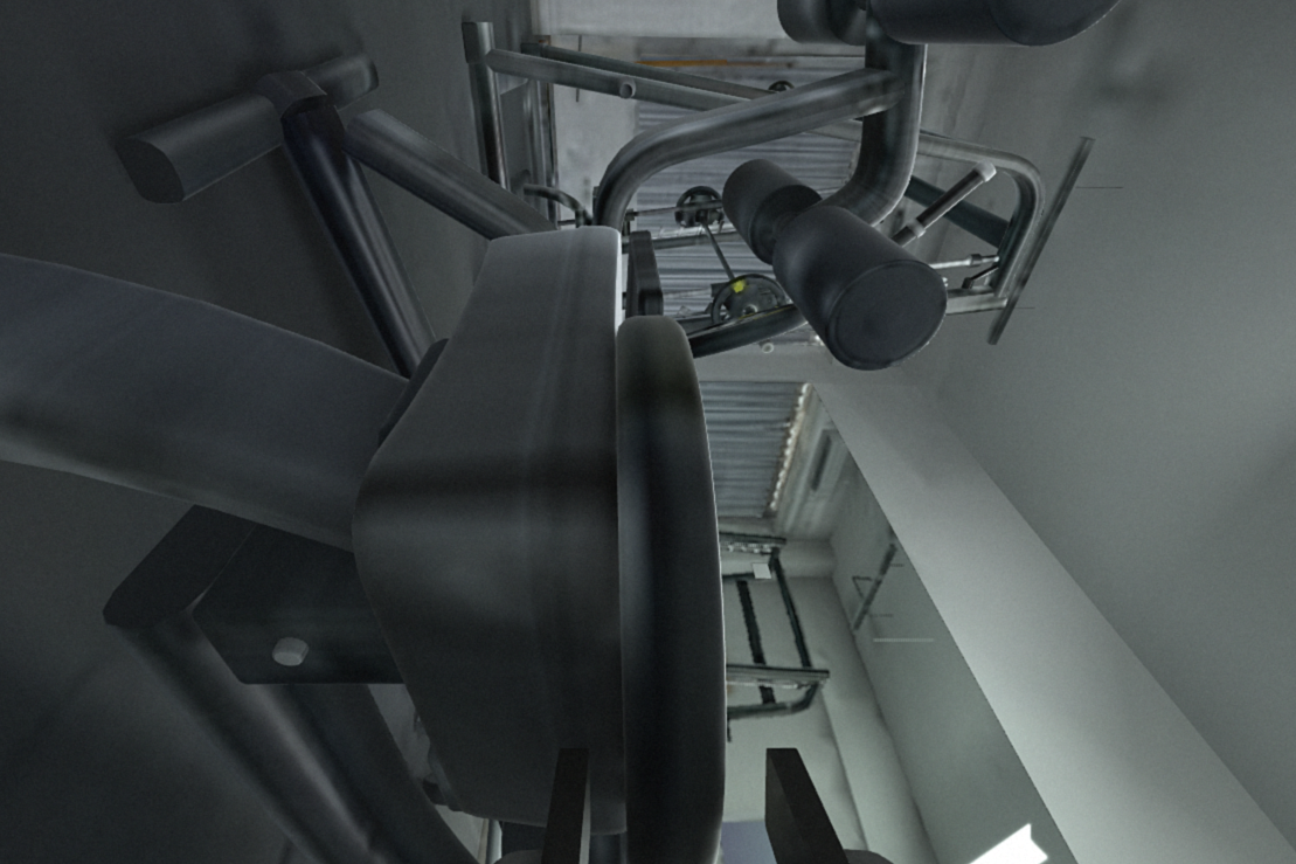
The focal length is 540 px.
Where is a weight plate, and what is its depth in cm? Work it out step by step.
Location: (677, 781)
Edges: (619, 602), (723, 600)
Apparent size = sqrt((723 - 619)^2 + (602 - 600)^2) = 104 px
Actual size ≈ 2.5 cm
Distance from the camera = focal length * actual size / apparent size = 540 * 2.5 / 104 = 13.0 cm
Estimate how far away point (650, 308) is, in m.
0.801
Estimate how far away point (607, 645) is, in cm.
16.6
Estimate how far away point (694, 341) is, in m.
0.840
